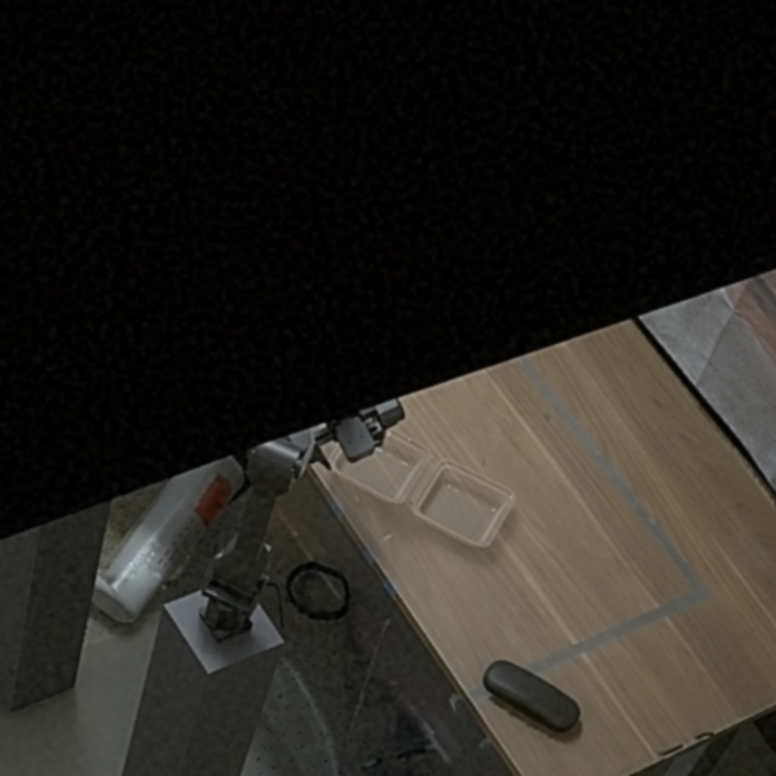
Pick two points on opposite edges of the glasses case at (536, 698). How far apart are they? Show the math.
Physical size ≈ 16.3 cm
Edge pixels: (487, 669), (576, 722)
Size in the image = √((576 − 487)² + (722 − 669)²) = 104 px
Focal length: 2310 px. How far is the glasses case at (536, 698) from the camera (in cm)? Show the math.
Depth = focal length × physical size / size in the image = 2310 × 16.3 / 104 = 362.0 cm
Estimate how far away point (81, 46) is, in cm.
197.5
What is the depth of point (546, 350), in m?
4.077
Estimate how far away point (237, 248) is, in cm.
188.5
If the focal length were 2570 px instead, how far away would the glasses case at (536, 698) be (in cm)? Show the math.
Depth = focal length × physical size / size in the image = 2570 × 16.3 / 104 = 402.8 cm
